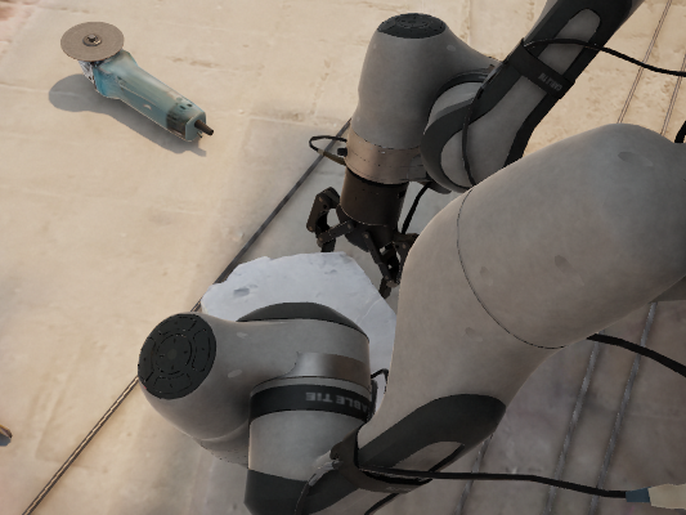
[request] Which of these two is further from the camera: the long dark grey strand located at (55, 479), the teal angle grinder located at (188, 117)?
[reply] The teal angle grinder, I'd say.
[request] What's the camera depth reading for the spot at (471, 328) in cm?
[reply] About 54.4 centimetres.
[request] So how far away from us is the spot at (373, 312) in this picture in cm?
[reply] I'd estimate 112.0 centimetres.
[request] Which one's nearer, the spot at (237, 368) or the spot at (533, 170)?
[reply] I'd say the spot at (533, 170).
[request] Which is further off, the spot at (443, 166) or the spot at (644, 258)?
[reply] My answer is the spot at (443, 166).
